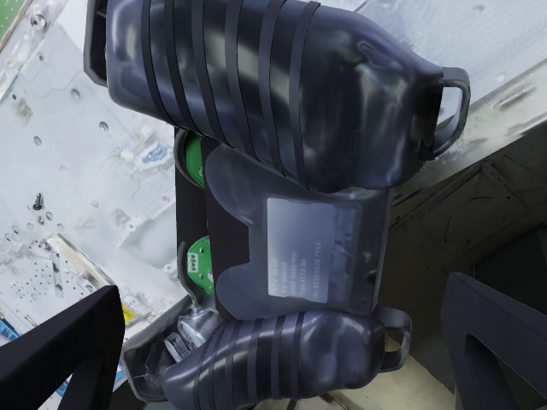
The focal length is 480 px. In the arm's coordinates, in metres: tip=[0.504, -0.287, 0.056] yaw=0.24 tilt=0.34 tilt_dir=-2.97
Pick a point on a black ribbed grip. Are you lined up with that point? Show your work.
Black ribbed grip: pixel (295, 112)
Spot straight below the gripper: (314, 239)
Error right in the picture ≈ -0.003 m
Error up in the picture ≈ 0.042 m
Picture right, in the arm's axes = (cos(yaw), sin(yaw)) = (cos(0.24), sin(0.24)) = (0.971, 0.238)
Picture up, in the arm's axes = (-sin(yaw), cos(yaw)) = (-0.238, 0.971)
Move = error right * picture right + error up * picture up = -0.003 * (0.971, 0.238) + 0.042 * (-0.238, 0.971) = (-0.013, 0.040) m
Target = tip + move = (0.504, -0.287) + (-0.013, 0.040) = (0.491, -0.247) m
Distance to move = sqrt((-0.013)^2 + 0.040^2) = 0.042 m
Lined up (within 0.02 m)? 0.042 >= 0.02, so no
